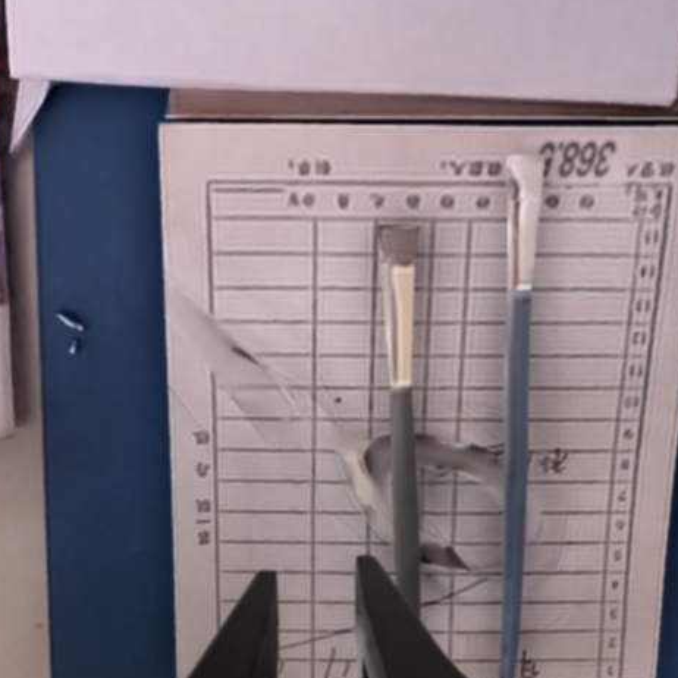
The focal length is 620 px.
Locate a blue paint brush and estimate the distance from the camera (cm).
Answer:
[520,278], 14.0 cm

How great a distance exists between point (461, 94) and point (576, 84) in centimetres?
2.4

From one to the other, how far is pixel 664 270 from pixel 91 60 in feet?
0.450

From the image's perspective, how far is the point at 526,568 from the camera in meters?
0.162

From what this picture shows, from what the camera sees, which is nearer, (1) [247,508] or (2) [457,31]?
(2) [457,31]

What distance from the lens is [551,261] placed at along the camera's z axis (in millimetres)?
145

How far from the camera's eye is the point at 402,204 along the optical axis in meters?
0.140

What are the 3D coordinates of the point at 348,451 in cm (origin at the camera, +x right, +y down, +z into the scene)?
(0.2, 2.7, 15.4)

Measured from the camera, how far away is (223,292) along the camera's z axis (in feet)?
0.470

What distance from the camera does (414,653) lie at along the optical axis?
72mm

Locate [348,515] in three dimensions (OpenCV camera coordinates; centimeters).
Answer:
(0.2, 4.4, 15.7)

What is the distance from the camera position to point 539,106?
0.140m

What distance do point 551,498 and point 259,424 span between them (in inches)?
2.93

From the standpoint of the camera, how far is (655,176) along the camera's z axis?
140 millimetres

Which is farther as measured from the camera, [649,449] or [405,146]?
[649,449]

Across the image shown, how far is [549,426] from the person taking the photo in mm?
155

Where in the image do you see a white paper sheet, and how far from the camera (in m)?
(34, 99), 0.136 m

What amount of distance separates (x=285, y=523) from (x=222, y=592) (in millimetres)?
25
